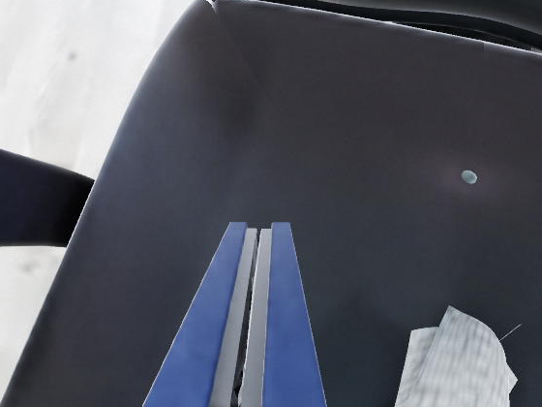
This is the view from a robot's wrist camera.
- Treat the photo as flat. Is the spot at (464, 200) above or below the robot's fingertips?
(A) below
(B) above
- B
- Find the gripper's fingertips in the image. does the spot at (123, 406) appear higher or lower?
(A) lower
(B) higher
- A
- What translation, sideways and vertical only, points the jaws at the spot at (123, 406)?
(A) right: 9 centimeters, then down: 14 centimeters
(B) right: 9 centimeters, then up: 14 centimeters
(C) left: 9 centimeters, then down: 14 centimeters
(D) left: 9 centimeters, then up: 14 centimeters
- C
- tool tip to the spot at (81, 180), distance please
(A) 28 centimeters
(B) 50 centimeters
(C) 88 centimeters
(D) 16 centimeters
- A
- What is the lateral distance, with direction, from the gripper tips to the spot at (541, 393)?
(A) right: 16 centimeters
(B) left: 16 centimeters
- A
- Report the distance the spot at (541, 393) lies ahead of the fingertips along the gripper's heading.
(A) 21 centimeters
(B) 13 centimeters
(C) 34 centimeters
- B
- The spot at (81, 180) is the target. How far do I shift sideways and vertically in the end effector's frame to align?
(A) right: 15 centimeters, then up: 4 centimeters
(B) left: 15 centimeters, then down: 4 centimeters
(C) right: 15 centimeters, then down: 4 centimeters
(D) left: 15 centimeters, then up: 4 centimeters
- B
